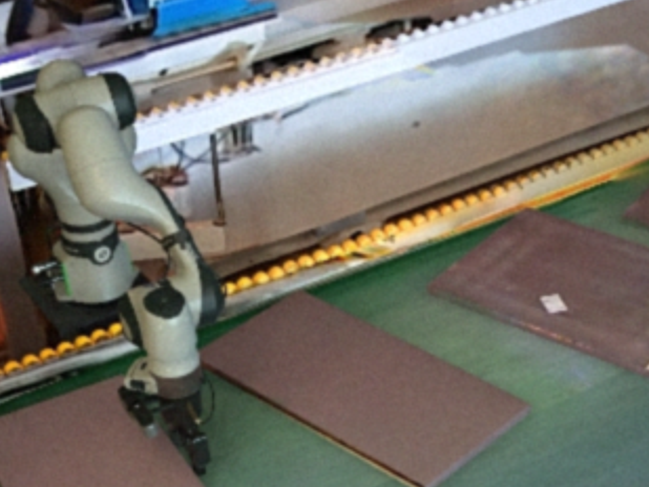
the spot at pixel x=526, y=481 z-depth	2.37 meters.
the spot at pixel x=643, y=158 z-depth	3.34 meters.
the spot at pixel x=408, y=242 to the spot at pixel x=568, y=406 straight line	0.65 meters.
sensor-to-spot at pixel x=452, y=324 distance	2.79 meters.
